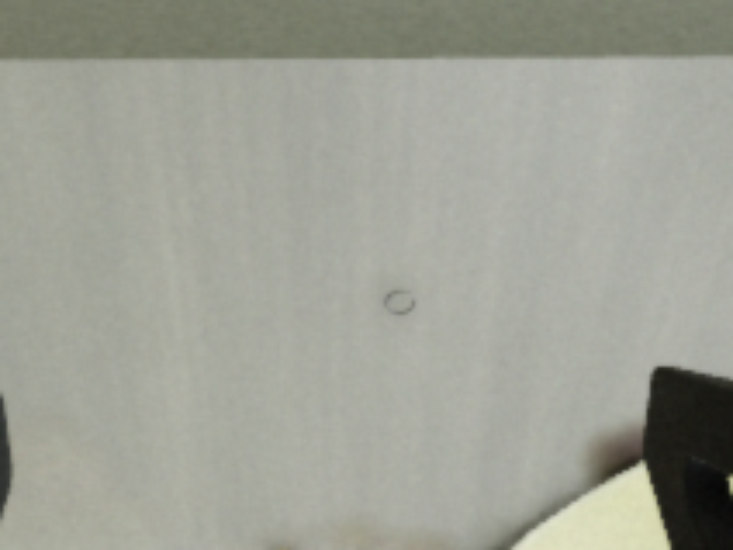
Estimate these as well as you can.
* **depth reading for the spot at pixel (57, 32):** 22.8 cm
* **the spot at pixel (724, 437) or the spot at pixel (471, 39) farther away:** The spot at pixel (471, 39)
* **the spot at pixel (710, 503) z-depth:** 12.1 cm
